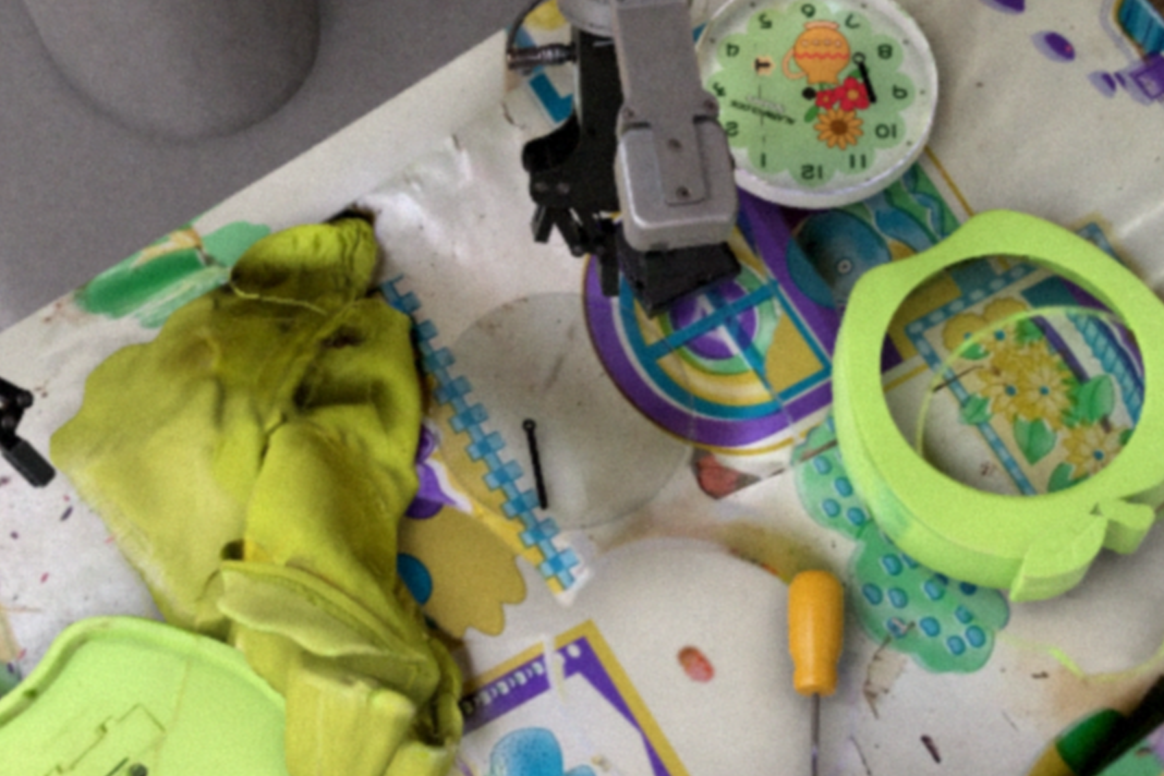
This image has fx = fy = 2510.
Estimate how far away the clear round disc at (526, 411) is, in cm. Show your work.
Real span ~ 12.2 cm
Edges: (432, 411), (693, 411)
Apparent span = 693 - 432 = 261 px
Depth = focal length * real span / apparent span = 2510 * 12.2 / 261 = 117.3 cm
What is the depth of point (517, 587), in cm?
113.1
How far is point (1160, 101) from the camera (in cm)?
122.0
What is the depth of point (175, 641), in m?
1.093
